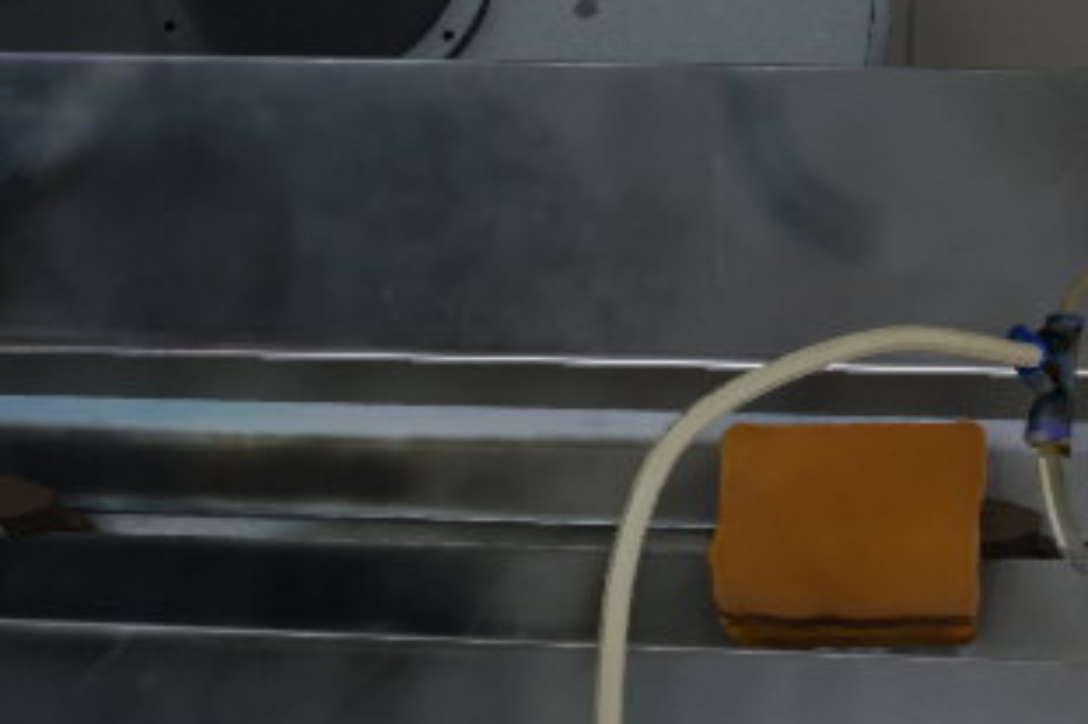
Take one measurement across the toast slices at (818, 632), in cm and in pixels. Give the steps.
True span: about 8.4 cm
Endpoints: (724, 630), (975, 637)
Apparent span = sqrt((975 - 724)^2 + (637 - 630)^2) = 251 px
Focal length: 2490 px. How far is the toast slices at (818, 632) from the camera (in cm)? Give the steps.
Depth = focal length * true span / apparent span = 2490 * 8.4 / 251 = 83.3 cm
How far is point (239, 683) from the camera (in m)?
0.806
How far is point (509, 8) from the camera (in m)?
1.387
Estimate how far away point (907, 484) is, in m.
0.832
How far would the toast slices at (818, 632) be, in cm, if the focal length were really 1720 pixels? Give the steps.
Depth = focal length * true span / apparent span = 1720 * 8.4 / 251 = 57.6 cm
